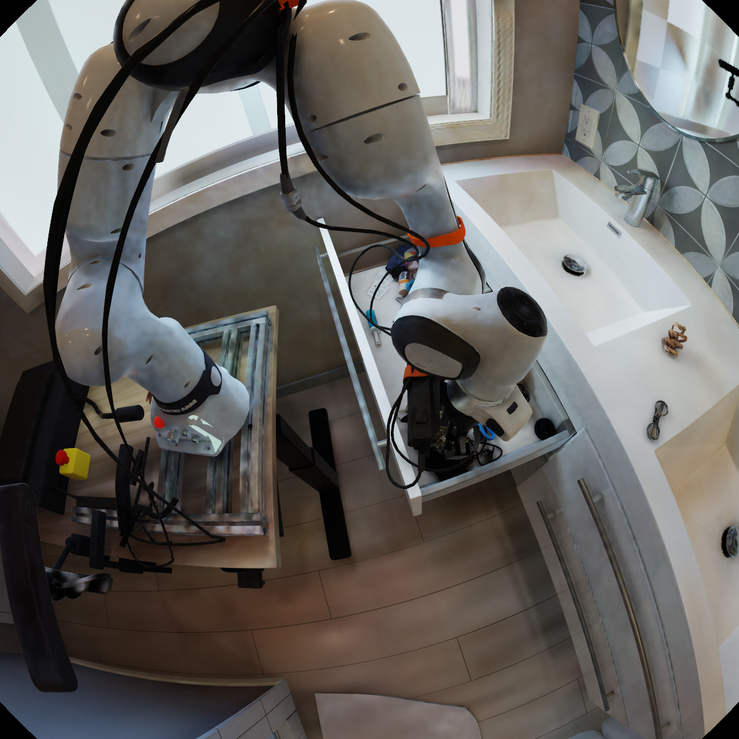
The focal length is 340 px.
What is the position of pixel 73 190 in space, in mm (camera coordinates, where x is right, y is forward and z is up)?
(-156, 114, 95)

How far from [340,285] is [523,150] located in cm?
71.4

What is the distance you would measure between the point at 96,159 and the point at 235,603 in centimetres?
146.0

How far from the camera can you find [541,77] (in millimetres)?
603

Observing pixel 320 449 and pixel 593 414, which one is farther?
pixel 320 449

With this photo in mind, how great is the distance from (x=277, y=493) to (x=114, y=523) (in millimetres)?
380

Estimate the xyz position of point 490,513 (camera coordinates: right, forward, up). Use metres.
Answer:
(0.457, 1.161, -0.544)

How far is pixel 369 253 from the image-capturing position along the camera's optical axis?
3.156 feet

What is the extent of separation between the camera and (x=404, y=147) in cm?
22.2

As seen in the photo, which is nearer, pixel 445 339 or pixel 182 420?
pixel 445 339

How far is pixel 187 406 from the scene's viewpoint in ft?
1.577

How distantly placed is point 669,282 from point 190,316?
1.334 metres

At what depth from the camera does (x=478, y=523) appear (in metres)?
1.149

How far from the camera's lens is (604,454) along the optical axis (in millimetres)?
436

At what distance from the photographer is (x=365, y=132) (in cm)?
20.9

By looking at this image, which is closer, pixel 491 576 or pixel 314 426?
pixel 491 576

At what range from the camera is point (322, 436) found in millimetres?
1304
